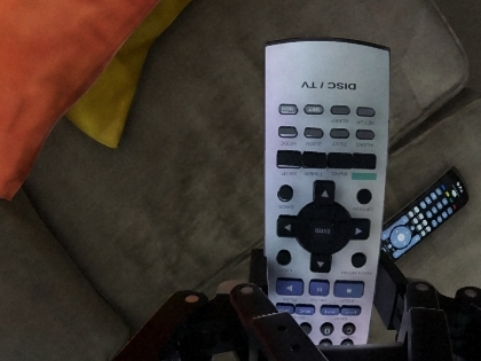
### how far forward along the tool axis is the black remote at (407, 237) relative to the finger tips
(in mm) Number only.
217

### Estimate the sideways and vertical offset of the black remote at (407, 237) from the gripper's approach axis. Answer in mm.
right 145, down 73

